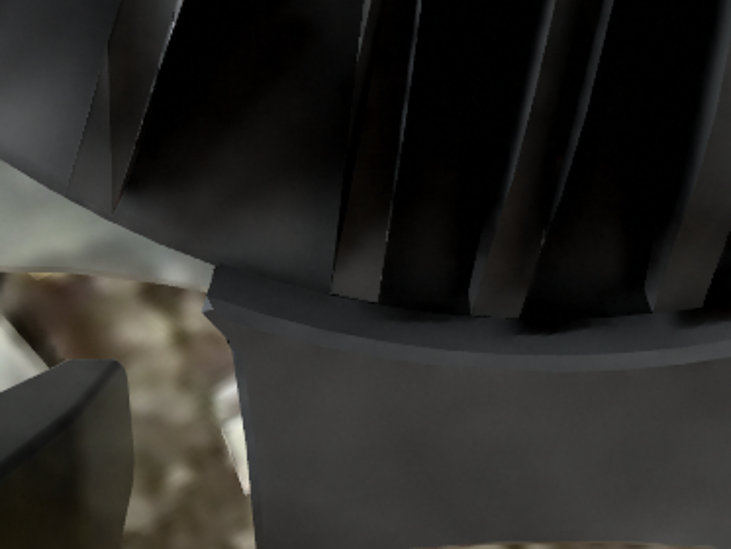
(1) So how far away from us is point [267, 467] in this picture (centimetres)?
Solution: The depth is 9.5 cm.
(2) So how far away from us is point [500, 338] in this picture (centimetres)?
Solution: The depth is 9.4 cm.
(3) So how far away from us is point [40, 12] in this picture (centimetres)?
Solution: The depth is 8.8 cm.
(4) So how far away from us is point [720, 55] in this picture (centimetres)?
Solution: The depth is 8.0 cm.
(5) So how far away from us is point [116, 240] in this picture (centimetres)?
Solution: The depth is 11.9 cm.
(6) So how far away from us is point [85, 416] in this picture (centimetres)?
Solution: The depth is 9.5 cm.
